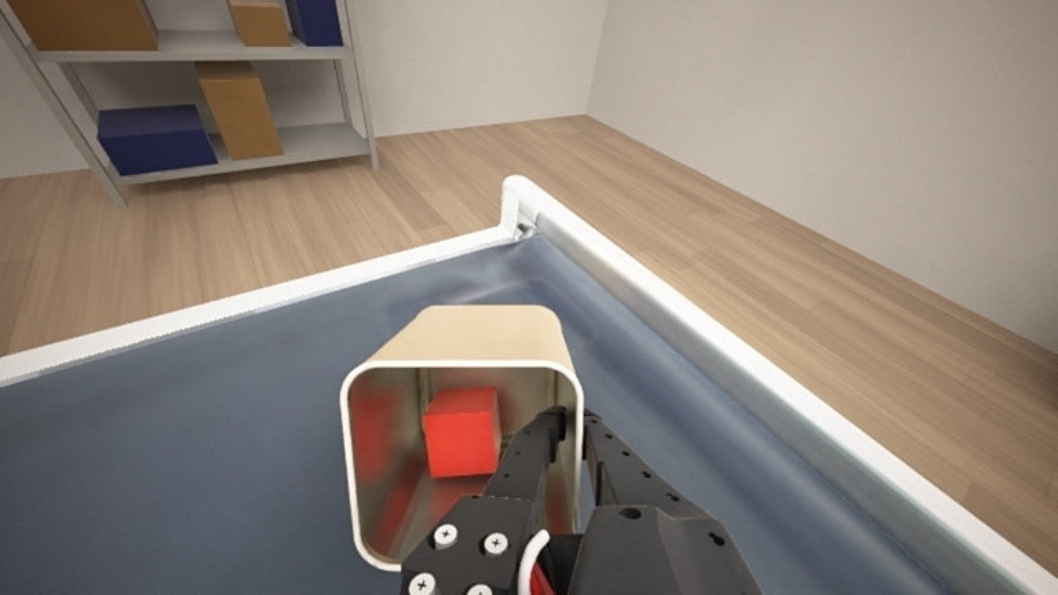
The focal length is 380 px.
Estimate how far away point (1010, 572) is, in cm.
17.8
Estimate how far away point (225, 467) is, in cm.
20.1
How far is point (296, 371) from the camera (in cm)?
24.8
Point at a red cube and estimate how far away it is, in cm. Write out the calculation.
Pixel: (453, 442)
Edge pixels: (459, 388), (465, 474)
Size in the image = √((465 − 459)² + (474 − 388)²) = 86 px
Real size ≈ 4.0 cm
Depth = focal length × real size / size in the image = 380 × 4.0 / 86 = 17.7 cm
